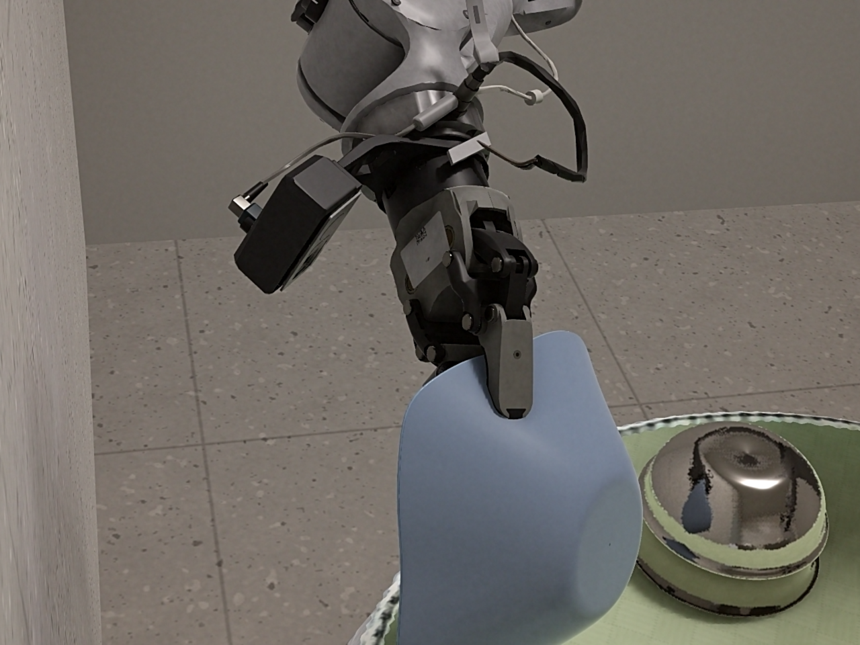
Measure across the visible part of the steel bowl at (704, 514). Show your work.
Real size ≈ 10.0 cm
Edge pixels: (723, 421), (743, 579)
Size in pixels = √((743 − 723)² + (579 − 421)²) = 159 px
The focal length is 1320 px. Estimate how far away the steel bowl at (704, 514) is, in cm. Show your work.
Distance from the camera = focal length × real size / size in pixels = 1320 × 10.0 / 159 = 83.0 cm
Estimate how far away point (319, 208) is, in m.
0.593
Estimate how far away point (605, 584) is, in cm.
66.7
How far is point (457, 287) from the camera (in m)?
0.646
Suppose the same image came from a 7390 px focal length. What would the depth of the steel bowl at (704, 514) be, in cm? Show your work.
Distance from the camera = focal length × real size / size in pixels = 7390 × 10.0 / 159 = 464.8 cm
